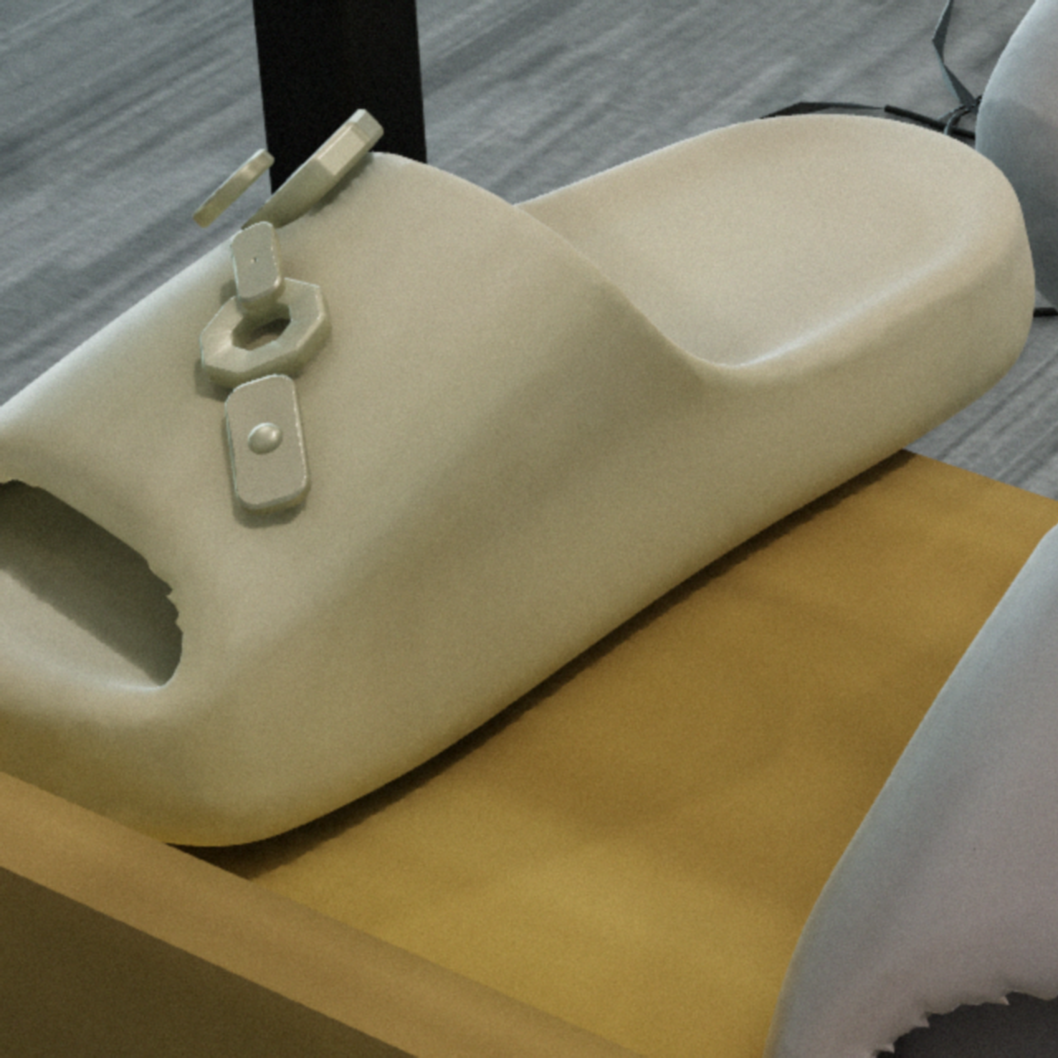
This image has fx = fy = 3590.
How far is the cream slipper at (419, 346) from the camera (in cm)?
60.8
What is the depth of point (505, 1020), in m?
0.426
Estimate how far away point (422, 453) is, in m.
0.573
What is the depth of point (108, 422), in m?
0.584
